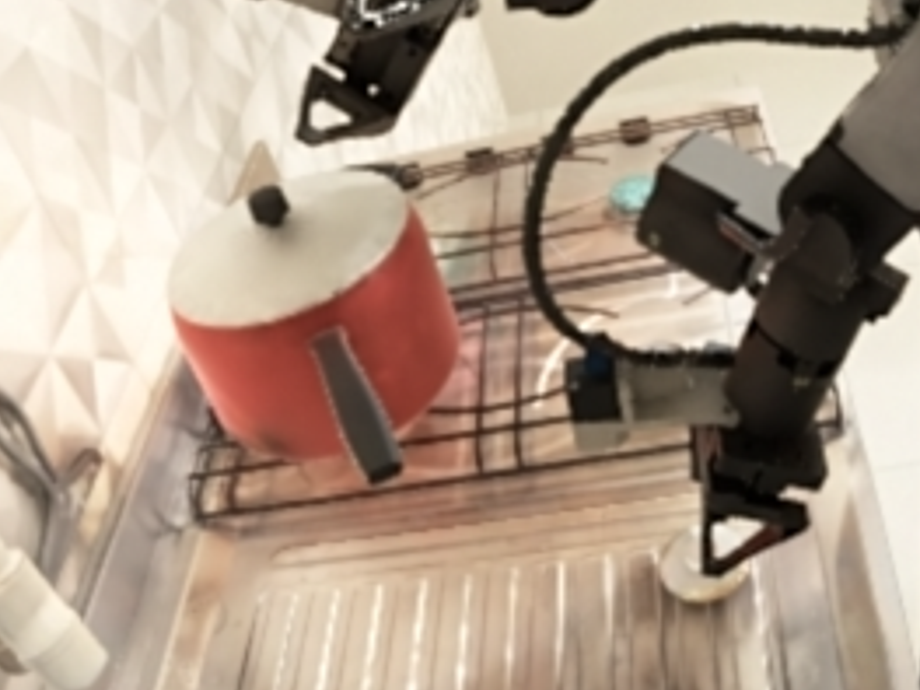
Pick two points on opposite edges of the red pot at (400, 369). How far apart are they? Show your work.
True span ≈ 18.7 cm
Edges: (220, 416), (458, 315)
Span in the image = √((458 − 220)² + (416 − 315)²) = 259 px
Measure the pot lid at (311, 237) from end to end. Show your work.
True span ≈ 18.3 cm
Edges: (164, 287), (407, 206)
Span in the image = √((407 − 164)² + (287 − 206)²) = 256 px
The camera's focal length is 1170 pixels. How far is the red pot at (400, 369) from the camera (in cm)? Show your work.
Depth = focal length × true span / span in the image = 1170 × 18.7 / 259 = 84.5 cm
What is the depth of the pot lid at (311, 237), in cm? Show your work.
Depth = focal length × true span / span in the image = 1170 × 18.3 / 256 = 83.6 cm
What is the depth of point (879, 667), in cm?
62.5
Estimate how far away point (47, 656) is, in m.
0.349
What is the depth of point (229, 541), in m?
0.875
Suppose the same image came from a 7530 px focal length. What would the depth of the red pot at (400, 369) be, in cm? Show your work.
Depth = focal length × true span / span in the image = 7530 × 18.7 / 259 = 543.7 cm
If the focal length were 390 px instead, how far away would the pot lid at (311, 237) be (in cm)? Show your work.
Depth = focal length × true span / span in the image = 390 × 18.3 / 256 = 27.9 cm
